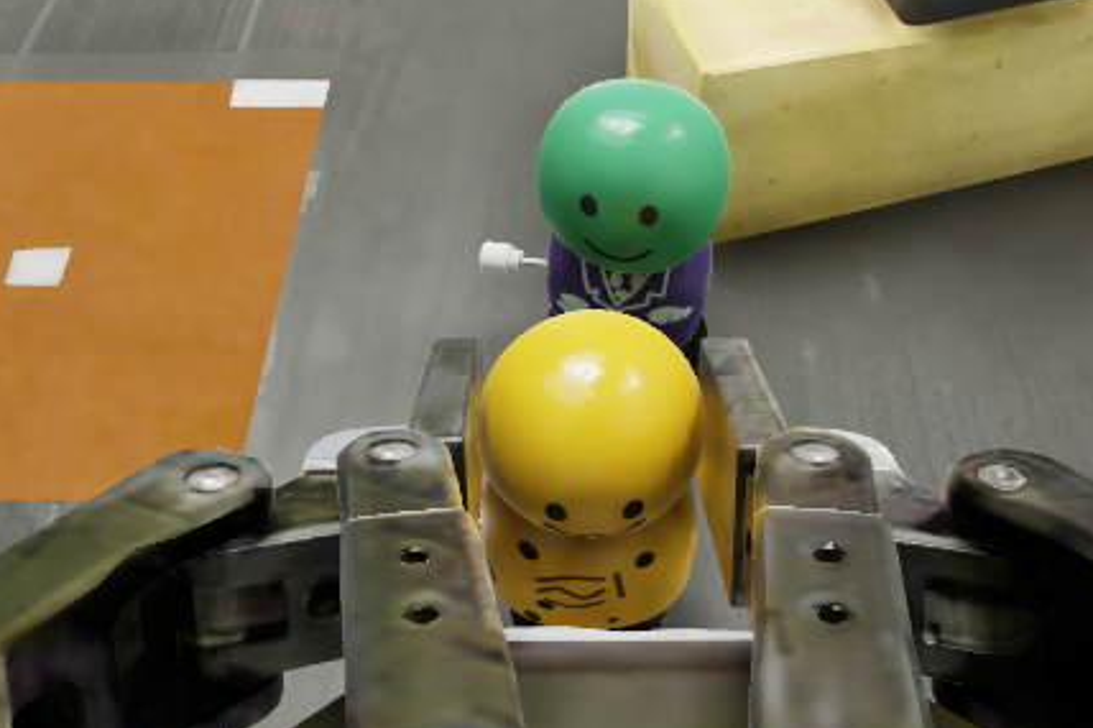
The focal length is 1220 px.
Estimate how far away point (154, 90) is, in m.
1.525
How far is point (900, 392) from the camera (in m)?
0.236
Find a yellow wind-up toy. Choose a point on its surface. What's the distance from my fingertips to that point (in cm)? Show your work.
Where the fingertips would meet: at (590, 404), depth ≈ 17.8 cm
Yellow wind-up toy: at (591, 486), depth ≈ 15.3 cm
Forward = object depth - fingertip depth = 15.3 - 17.8 = -2.5 cm
Right of the fingertips ≈ -0.1 cm
Down from the fingertips ≈ 0.7 cm
Total distance = √(forward² + right² + down²) = √((-2.5)² + (-0.1)² + 0.7²) = 2.6 cm
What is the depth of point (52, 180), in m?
1.410
